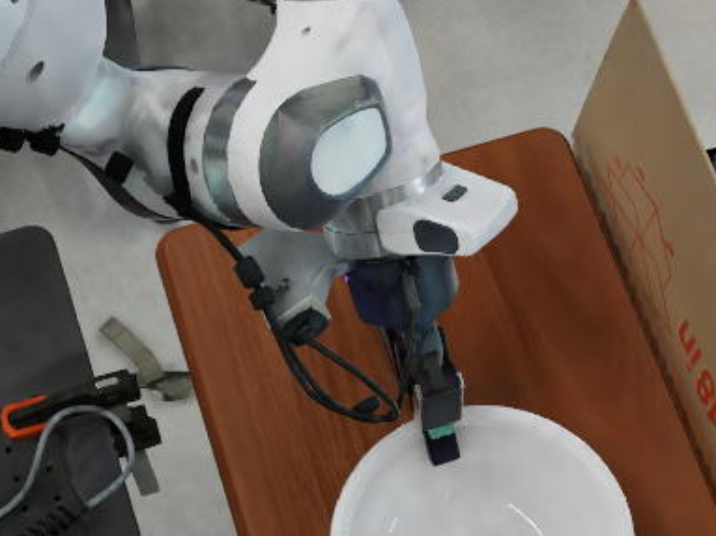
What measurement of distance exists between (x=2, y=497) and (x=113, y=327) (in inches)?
33.18

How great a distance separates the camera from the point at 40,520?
1.49m

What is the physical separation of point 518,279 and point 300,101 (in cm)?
40.9

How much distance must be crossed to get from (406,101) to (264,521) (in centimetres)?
37.1

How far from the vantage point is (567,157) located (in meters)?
1.63

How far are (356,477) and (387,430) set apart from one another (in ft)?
0.41

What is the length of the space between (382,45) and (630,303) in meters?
0.39

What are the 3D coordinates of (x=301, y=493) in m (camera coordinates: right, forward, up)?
(-0.042, 1.508, -0.168)

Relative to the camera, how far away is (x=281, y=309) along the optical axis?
1.30m

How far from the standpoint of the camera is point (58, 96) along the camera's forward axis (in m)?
1.07

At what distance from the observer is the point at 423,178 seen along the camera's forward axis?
1317 mm

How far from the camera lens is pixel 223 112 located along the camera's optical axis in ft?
4.06

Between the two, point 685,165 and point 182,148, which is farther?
point 685,165

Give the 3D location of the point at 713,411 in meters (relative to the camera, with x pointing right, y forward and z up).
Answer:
(0.265, 1.509, -0.107)

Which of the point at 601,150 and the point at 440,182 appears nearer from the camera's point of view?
the point at 440,182

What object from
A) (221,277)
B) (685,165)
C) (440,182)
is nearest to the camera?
(440,182)

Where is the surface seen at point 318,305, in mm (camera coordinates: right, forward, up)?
(-25, 1294, -24)

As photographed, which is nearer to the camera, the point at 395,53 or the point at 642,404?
the point at 395,53

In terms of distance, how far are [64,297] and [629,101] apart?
1.556 ft

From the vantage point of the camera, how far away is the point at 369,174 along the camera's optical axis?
4.124ft

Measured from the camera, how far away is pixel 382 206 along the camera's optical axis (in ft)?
4.30

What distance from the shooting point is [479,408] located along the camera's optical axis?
143.1 cm

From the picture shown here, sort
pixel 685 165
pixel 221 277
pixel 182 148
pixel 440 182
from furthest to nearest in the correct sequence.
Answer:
pixel 221 277
pixel 685 165
pixel 440 182
pixel 182 148
